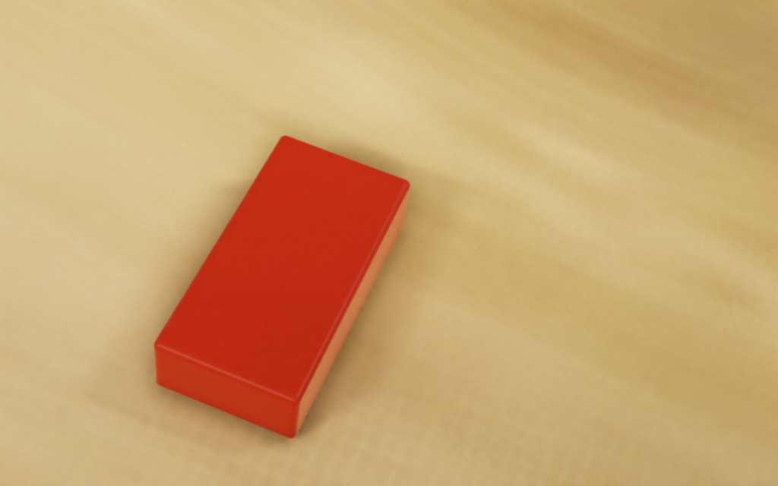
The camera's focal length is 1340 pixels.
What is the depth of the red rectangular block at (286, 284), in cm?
27.0
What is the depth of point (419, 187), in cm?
30.2
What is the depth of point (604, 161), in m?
0.31
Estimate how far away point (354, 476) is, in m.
0.26
